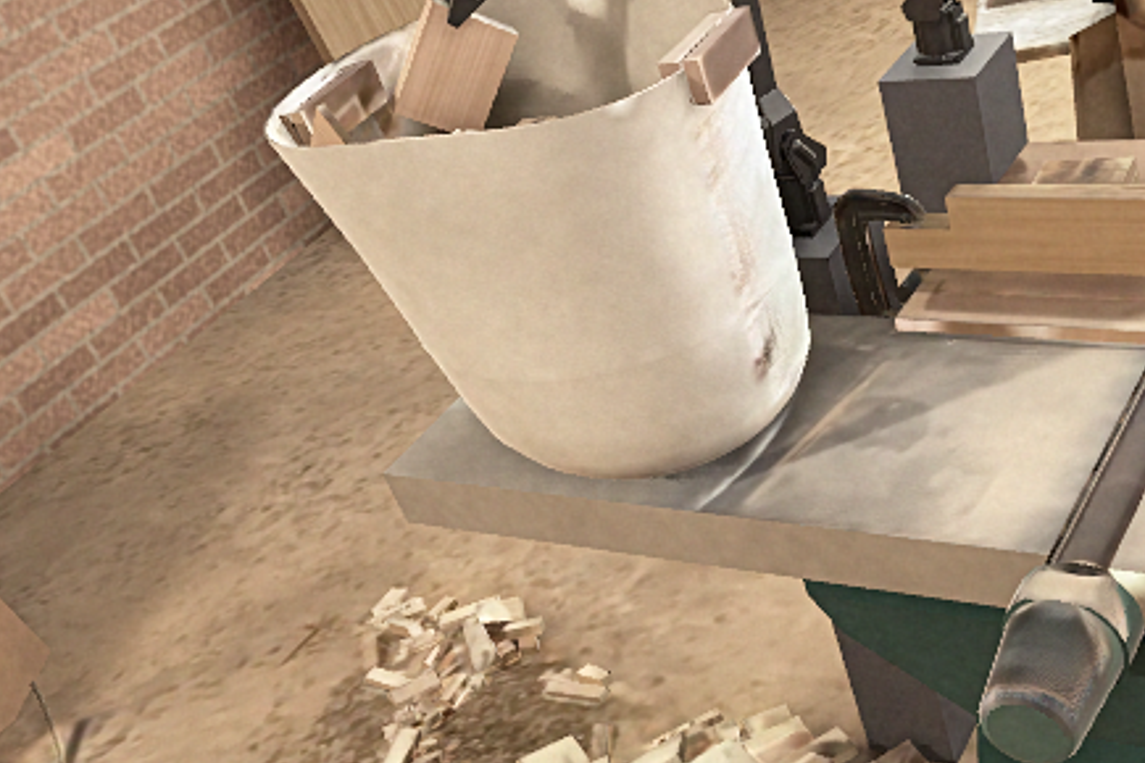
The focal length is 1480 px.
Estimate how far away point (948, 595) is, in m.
1.267
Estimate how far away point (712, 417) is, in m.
1.341
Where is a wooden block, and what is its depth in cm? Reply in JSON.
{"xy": [440, 90], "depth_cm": 137.9}
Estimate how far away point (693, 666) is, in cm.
245.9
